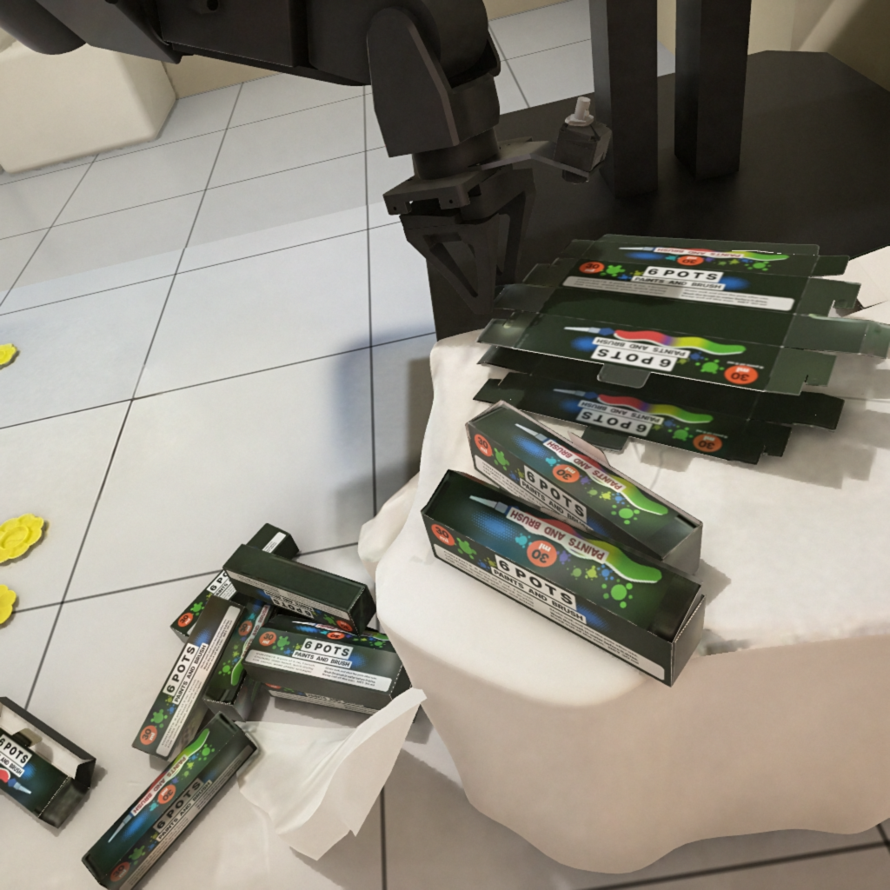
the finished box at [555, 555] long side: 16.5 cm
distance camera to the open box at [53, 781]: 70.6 cm
